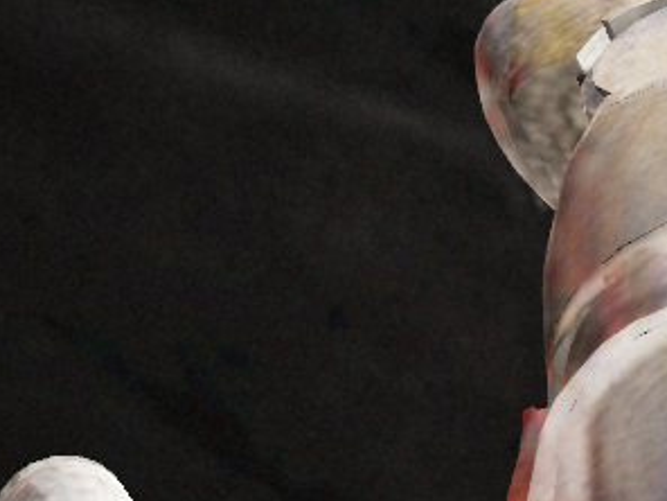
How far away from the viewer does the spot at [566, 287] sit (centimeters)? approx. 8.9 centimeters
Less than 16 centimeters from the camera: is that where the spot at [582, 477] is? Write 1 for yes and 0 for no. 1
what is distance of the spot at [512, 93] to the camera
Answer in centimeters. approx. 11.5 centimeters
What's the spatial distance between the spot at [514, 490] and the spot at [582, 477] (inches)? approx. 0.4 inches
